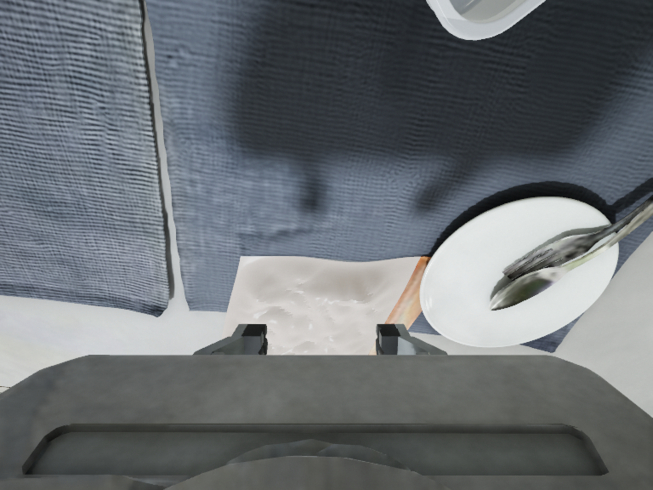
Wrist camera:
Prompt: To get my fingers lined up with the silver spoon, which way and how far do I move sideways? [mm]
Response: Right 161 millimetres.

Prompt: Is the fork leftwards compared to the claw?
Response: Nope.

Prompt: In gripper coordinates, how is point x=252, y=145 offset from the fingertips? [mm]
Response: Left 43 millimetres, up 105 millimetres, forward 40 millimetres.

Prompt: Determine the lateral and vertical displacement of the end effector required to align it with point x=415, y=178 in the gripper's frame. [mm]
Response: Right 60 millimetres, up 85 millimetres.

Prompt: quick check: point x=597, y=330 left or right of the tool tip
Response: Right.

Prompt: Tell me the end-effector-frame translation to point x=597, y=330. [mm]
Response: Right 245 millimetres, down 47 millimetres, forward 101 millimetres.

